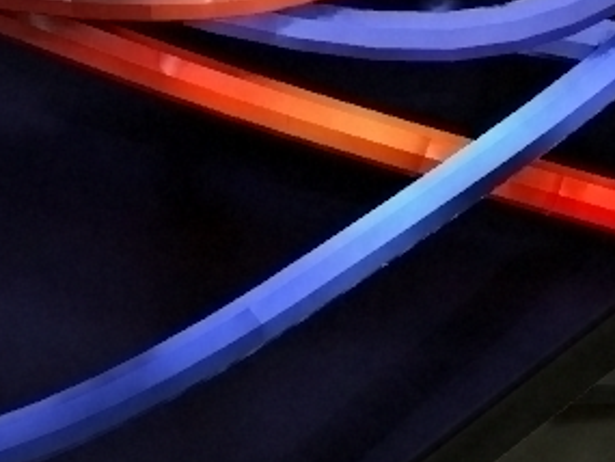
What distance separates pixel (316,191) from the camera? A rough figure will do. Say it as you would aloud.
sixty-one centimetres
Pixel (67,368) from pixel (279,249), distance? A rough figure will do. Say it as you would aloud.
three centimetres
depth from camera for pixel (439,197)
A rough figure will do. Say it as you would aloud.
fifty-eight centimetres
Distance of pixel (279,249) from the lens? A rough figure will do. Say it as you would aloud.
sixty centimetres
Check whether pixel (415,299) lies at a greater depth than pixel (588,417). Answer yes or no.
no
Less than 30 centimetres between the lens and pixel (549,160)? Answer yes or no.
no
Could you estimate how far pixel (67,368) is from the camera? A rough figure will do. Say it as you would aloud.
fifty-nine centimetres
